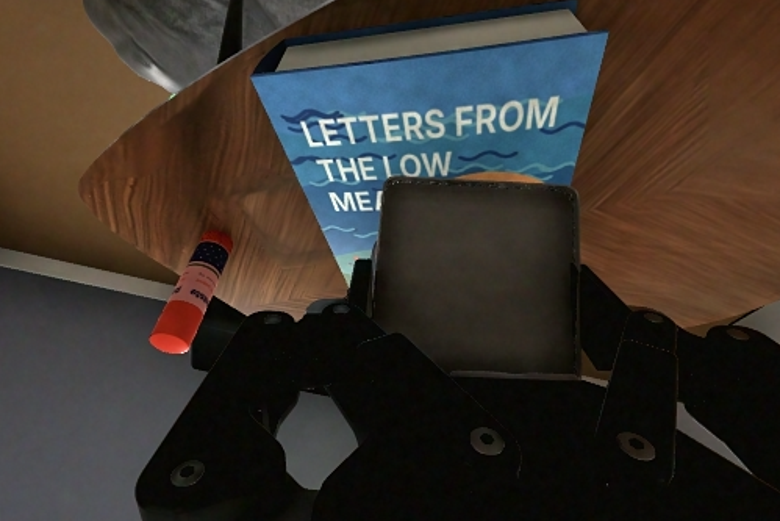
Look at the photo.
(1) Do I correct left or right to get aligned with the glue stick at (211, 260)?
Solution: left
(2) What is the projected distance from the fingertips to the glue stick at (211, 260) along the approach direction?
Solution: 5.7 inches
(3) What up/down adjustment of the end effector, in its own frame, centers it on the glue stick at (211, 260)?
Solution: down: 2.3 inches
